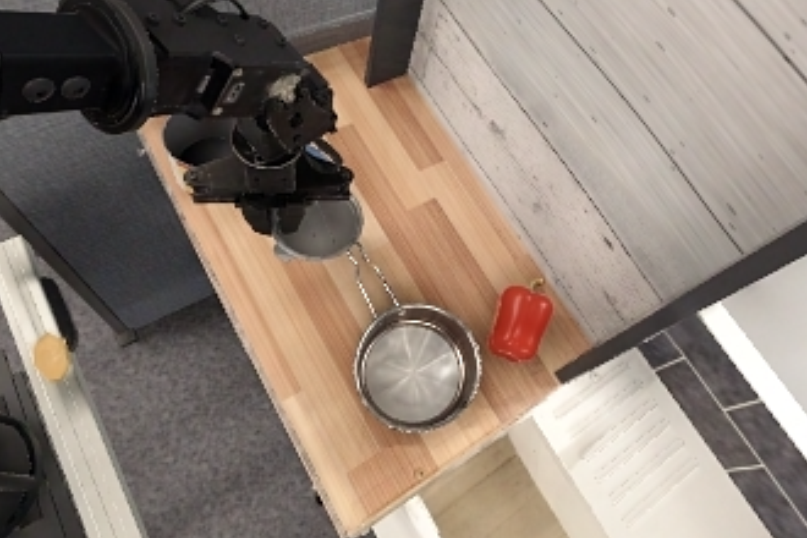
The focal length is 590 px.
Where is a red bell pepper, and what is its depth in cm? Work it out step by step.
Position in the image: (536, 309)
Edge pixels: (504, 359), (536, 279)
Span in pixels = √((536 - 504)² + (359 - 279)²) = 86 px
Actual span ≈ 7.3 cm
Distance = focal length · actual span / span in pixels = 590 · 7.3 / 86 = 50.1 cm
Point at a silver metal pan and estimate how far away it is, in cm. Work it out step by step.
Position in the image: (419, 358)
Edge pixels: (359, 339), (471, 332)
Span in pixels = √((471 - 359)² + (339 - 332)²) = 112 px
Actual span ≈ 8.8 cm
Distance = focal length · actual span / span in pixels = 590 · 8.8 / 112 = 46.4 cm
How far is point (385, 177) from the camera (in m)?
0.555
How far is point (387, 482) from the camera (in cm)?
44.1
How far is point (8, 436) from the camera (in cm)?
36.3
